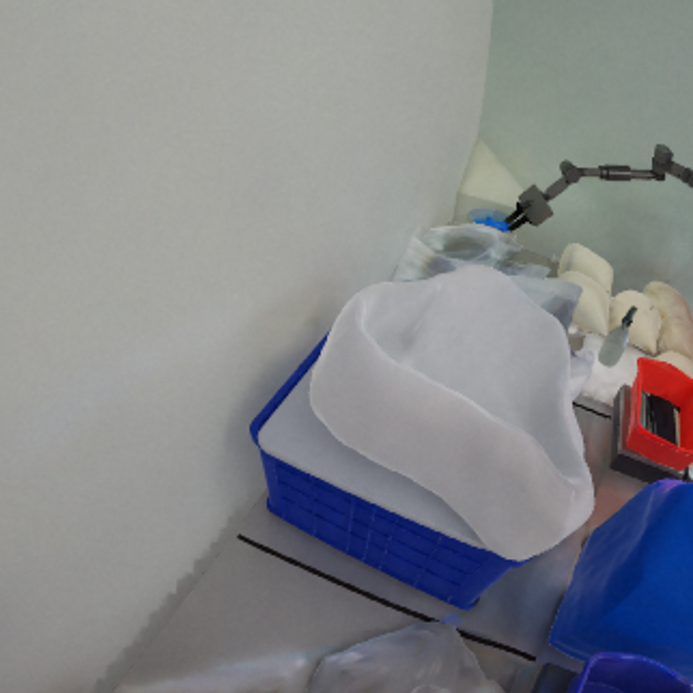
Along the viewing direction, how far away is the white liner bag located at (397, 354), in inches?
Close to 28.3 inches.
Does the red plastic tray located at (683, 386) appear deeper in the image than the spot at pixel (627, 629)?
Yes
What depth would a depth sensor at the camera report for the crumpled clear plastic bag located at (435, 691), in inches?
Its depth is about 21.3 inches.
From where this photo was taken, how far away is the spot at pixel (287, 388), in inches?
It's about 29.0 inches away.
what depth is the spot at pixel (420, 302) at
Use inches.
28.8 inches or so.
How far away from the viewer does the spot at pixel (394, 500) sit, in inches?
Depth: 22.8 inches.
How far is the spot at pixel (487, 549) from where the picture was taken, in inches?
Its depth is about 20.9 inches.
